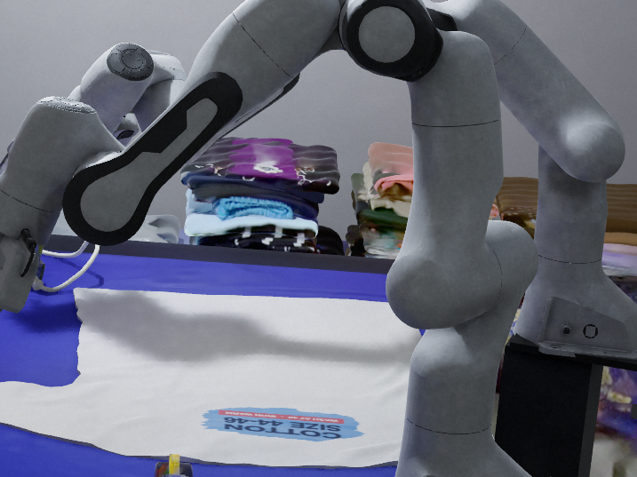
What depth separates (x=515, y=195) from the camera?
14.517 feet

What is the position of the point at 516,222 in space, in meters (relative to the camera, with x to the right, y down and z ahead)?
(0.352, -0.028, 4.310)

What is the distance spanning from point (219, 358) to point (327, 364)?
0.16m

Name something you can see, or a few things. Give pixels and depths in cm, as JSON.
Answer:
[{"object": "folded patterned garment", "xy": [309, 168], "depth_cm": 429.7}, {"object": "iron cord", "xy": [82, 271], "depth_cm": 390.0}, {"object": "folded purple cloth", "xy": [258, 154], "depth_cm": 437.5}, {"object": "folded brown cloth", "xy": [611, 236], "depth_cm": 429.8}]

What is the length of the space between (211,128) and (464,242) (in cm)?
33.7

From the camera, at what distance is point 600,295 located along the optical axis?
379.8 centimetres

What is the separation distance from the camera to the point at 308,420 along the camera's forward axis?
3428 mm

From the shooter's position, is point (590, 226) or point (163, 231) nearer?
point (590, 226)

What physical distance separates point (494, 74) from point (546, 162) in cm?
87.2

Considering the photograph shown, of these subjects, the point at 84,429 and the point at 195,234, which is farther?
the point at 195,234

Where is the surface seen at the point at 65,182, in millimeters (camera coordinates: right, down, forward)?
(-310, -69, 2969)

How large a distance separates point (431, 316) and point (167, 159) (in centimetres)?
36.9

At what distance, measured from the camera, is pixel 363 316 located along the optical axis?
3.90 meters

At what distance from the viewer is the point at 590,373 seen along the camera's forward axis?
380.5 centimetres

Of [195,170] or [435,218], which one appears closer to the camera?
[435,218]

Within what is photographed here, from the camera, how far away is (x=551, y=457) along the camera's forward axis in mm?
3860

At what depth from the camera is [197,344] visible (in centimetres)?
369.4

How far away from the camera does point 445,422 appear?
9.911 ft
